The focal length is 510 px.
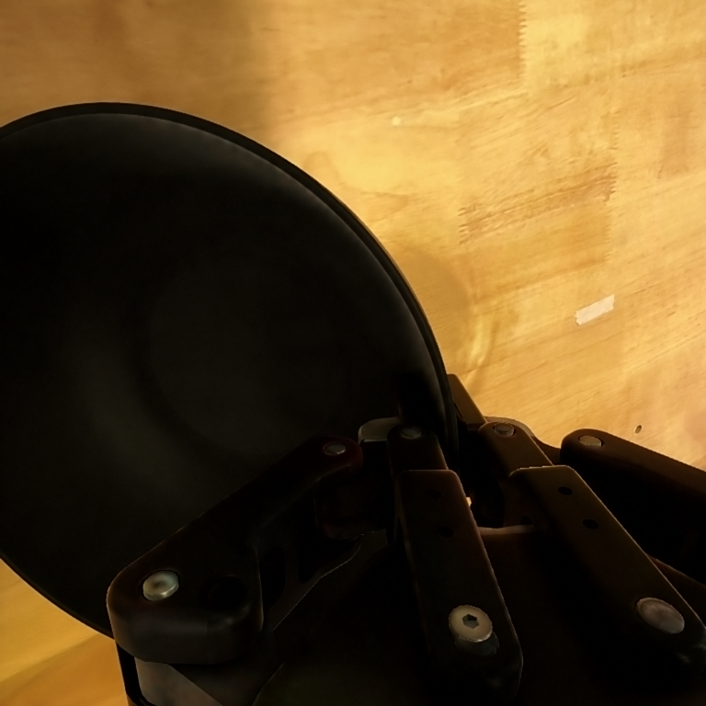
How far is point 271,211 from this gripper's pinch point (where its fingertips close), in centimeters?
8.1

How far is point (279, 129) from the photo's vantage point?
24.7cm

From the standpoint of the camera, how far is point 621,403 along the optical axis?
453 millimetres

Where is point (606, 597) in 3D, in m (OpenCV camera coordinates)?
(0.035, 0.034, 0.071)

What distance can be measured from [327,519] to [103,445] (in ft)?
0.457

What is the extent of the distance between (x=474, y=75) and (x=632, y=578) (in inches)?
11.11

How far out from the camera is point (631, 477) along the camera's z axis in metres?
0.108

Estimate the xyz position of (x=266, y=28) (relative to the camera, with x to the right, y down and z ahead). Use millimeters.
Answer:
(-39, -145, 230)

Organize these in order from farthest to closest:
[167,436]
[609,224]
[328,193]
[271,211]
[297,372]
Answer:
[609,224] > [167,436] > [297,372] > [271,211] > [328,193]

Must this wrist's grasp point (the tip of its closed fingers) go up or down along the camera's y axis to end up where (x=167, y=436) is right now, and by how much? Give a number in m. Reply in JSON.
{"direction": "down", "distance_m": 0.020}

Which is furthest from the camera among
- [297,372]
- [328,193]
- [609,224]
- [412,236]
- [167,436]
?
[609,224]

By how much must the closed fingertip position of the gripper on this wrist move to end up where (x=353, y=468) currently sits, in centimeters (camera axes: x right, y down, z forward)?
(-2.2, 0.9, -5.7)

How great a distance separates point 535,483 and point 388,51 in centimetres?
24.0

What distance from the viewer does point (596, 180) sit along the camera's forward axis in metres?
0.352

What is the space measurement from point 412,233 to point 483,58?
0.101 m

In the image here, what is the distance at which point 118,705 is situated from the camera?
314mm

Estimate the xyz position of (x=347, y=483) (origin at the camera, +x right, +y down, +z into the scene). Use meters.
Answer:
(-0.001, 0.028, 0.112)

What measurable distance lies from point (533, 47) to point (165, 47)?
0.672 feet

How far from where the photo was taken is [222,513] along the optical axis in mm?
93

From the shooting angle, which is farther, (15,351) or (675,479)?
(15,351)

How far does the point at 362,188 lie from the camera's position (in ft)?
0.907

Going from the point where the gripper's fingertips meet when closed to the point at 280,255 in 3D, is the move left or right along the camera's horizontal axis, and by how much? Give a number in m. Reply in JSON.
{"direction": "left", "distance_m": 0.048}

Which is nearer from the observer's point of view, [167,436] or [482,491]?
[482,491]

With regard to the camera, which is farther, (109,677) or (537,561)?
(109,677)

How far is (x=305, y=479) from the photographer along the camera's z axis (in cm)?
10.3

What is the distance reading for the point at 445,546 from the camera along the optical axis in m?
0.080

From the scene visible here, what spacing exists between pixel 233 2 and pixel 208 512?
22.2 cm
